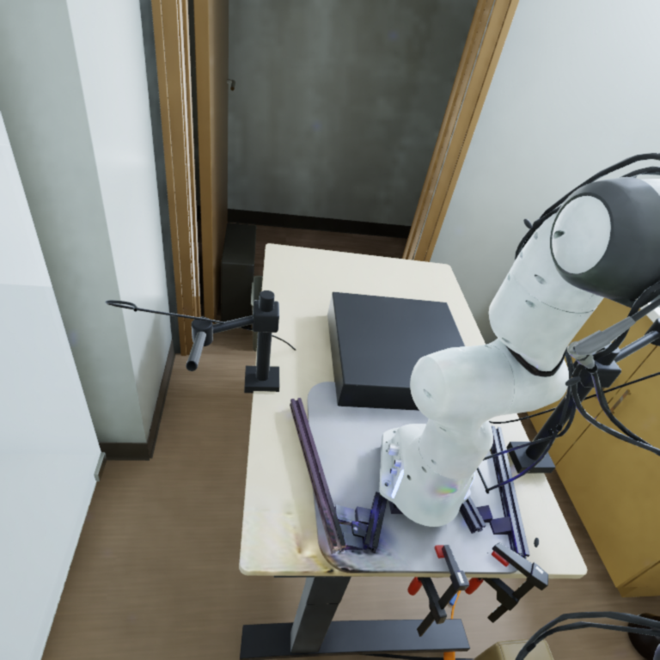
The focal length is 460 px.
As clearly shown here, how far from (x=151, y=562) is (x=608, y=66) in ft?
7.147

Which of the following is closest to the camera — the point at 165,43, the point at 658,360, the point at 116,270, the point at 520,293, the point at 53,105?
the point at 520,293

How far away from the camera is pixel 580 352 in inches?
15.29

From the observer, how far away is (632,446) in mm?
1518

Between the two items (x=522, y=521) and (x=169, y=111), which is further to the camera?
(x=169, y=111)

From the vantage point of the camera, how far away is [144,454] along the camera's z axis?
173.4 centimetres

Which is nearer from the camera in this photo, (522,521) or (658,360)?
(522,521)

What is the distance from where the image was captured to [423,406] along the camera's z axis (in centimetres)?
66.3

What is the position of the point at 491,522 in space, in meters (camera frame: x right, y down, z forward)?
(0.328, 0.393, 0.943)

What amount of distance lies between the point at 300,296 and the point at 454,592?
2.906ft

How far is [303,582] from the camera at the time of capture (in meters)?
1.510

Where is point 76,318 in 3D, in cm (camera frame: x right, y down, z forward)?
(-70.8, -3.2, 129.2)

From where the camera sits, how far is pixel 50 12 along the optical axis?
83.4cm

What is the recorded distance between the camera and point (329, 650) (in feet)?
4.254

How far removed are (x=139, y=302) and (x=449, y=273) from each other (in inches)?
42.05

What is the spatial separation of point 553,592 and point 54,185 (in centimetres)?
194.6

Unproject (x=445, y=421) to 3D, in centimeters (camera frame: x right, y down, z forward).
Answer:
(16.7, 13.2, 67.0)

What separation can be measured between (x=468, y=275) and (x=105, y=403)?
151.6 centimetres

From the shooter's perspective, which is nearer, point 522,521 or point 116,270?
point 522,521

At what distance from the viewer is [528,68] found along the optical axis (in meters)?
1.490

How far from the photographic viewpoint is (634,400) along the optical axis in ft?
4.983

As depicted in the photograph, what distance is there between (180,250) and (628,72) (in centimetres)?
167.8

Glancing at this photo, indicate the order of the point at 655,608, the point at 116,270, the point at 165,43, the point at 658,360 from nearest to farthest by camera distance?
the point at 116,270 → the point at 165,43 → the point at 658,360 → the point at 655,608
